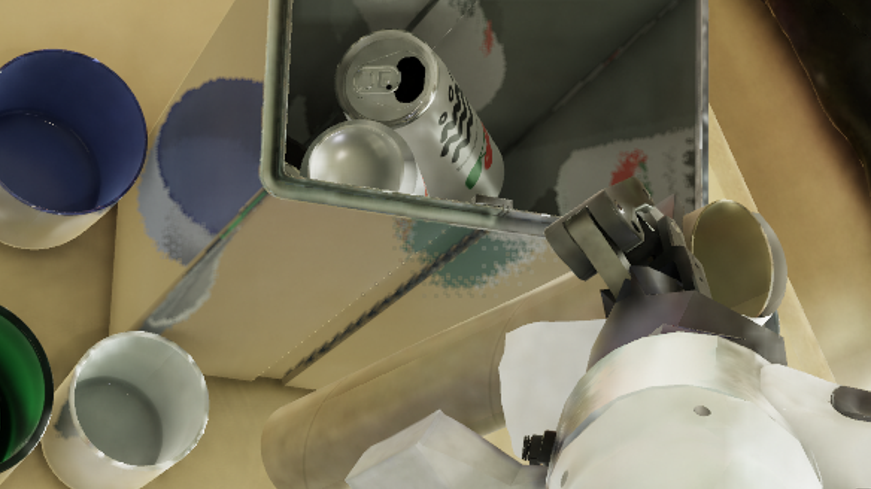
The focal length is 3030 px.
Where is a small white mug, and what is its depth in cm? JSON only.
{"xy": [149, 395], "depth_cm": 169.0}
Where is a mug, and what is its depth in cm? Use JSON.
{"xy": [63, 133], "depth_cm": 172.5}
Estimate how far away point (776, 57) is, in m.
2.30
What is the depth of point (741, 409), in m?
0.93
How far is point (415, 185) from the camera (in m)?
1.47
